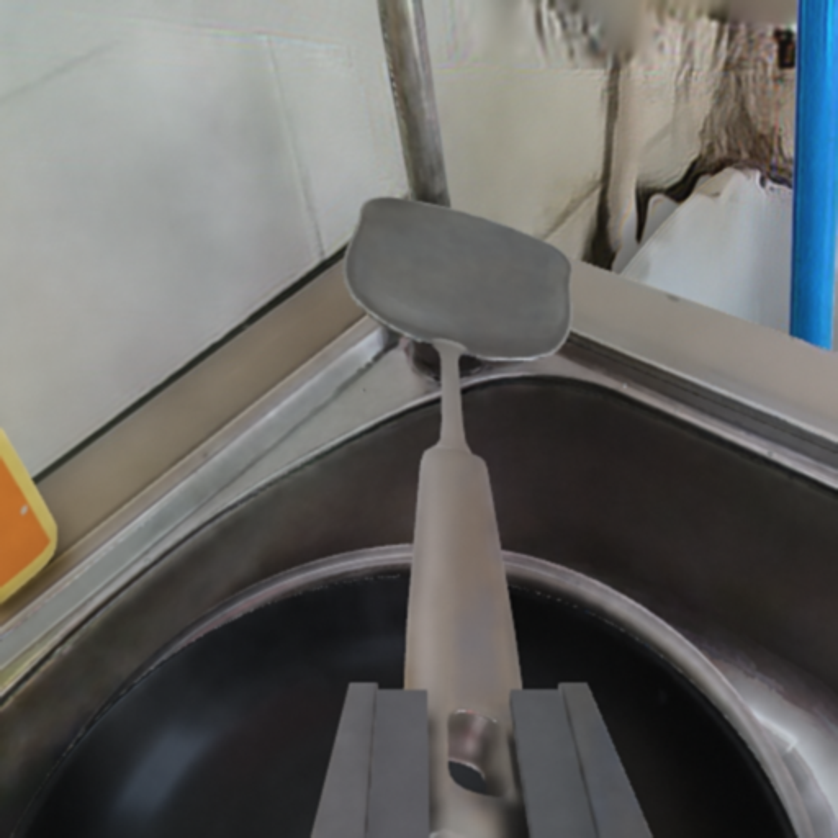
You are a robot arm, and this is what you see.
[INFO] axial distance tip to the metal tap spout at (x=419, y=108): 32.9 cm
[INFO] the metal tap spout at (x=419, y=108) alignment move from the tool axis: 0.7 cm to the left and 9.7 cm up
